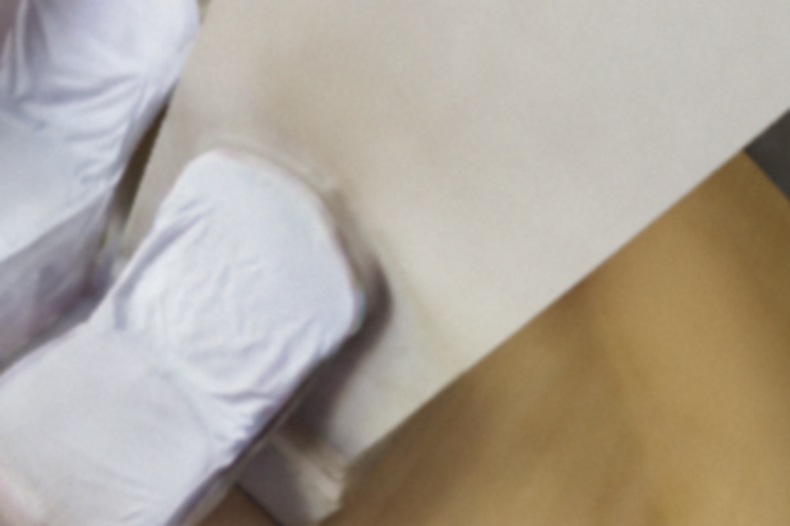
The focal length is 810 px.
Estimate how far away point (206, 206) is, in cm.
128.4
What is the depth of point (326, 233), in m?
1.197
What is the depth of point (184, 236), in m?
1.340
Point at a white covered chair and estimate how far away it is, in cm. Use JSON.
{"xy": [245, 311], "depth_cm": 134.7}
